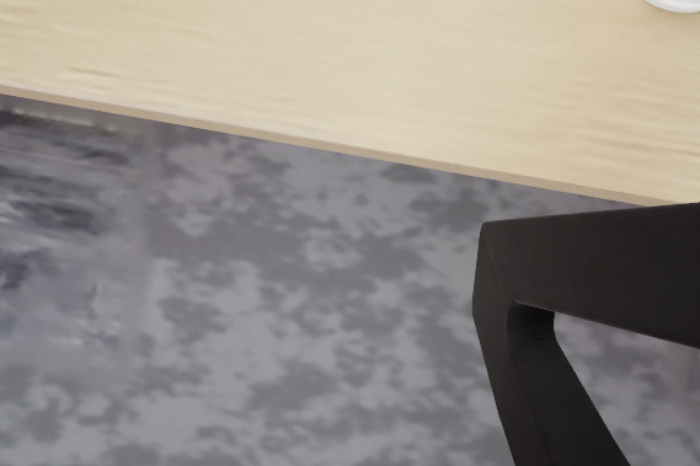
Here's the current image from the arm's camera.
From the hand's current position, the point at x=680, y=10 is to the right.
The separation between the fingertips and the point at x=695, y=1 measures 228 millimetres.
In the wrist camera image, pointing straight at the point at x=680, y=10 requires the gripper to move up.
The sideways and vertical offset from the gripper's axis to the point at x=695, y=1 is 156 millimetres to the right and 38 millimetres up.
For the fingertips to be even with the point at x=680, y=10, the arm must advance 164 millimetres.
